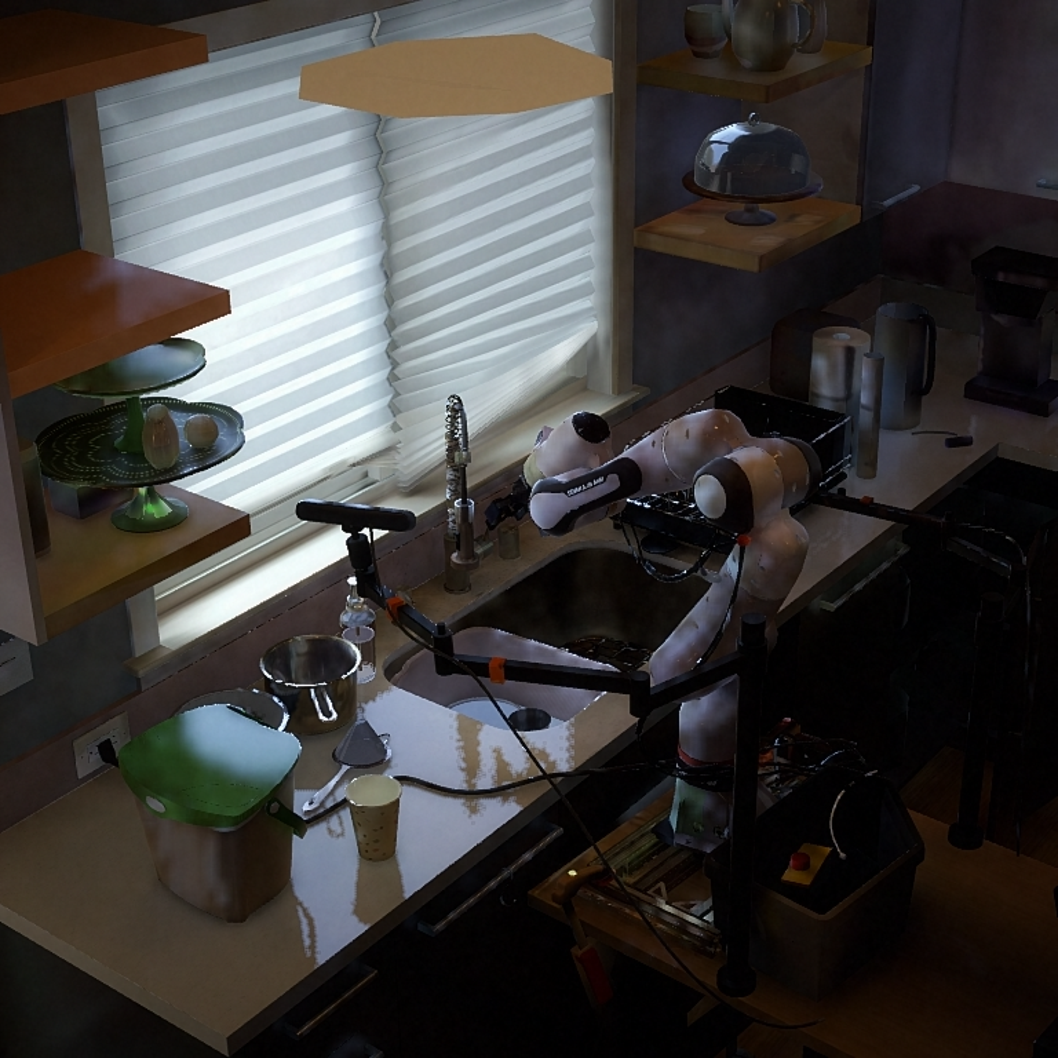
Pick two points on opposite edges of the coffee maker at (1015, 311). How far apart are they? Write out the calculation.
True size ~ 37.0 cm
Edges: (1010, 408), (1019, 251)
Size in pixels = sqrt((1019 - 1010)**2 + (408 - 251)**2) = 157 px
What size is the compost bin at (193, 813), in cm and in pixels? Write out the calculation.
True size ~ 31.3 cm
Edges: (193, 709), (262, 906)
Size in pixels = sqrt((262 - 193)**2 + (906 - 709)**2) = 209 px
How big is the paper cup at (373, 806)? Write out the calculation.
True size ~ 13.4 cm
Edges: (373, 774), (373, 862)
Size in pixels = 862 - 774 = 88 px
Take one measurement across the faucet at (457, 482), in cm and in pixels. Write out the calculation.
True size ~ 32.0 cm
Edges: (451, 395), (465, 571)
Size in pixels = sqrt((465 - 451)**2 + (571 - 395)**2) = 177 px
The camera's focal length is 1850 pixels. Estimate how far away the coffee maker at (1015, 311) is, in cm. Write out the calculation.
Depth = focal length * true size / size in pixels = 1850 * 37.0 / 157 = 436.0 cm
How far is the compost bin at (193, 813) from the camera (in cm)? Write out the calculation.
Depth = focal length * true size / size in pixels = 1850 * 31.3 / 209 = 277.1 cm
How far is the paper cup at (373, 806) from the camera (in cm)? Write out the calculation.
Depth = focal length * true size / size in pixels = 1850 * 13.4 / 88 = 281.7 cm
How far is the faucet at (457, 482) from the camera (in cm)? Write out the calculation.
Depth = focal length * true size / size in pixels = 1850 * 32.0 / 177 = 334.5 cm
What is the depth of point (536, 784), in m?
3.041
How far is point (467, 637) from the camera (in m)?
3.558
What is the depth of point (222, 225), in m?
3.065
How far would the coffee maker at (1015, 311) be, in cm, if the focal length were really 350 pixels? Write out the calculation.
Depth = focal length * true size / size in pixels = 350 * 37.0 / 157 = 82.5 cm
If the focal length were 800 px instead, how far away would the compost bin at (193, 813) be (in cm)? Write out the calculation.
Depth = focal length * true size / size in pixels = 800 * 31.3 / 209 = 119.8 cm
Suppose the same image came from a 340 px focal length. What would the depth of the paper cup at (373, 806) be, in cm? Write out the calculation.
Depth = focal length * true size / size in pixels = 340 * 13.4 / 88 = 51.8 cm
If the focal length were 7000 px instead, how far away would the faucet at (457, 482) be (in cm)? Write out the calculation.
Depth = focal length * true size / size in pixels = 7000 * 32.0 / 177 = 1265.5 cm
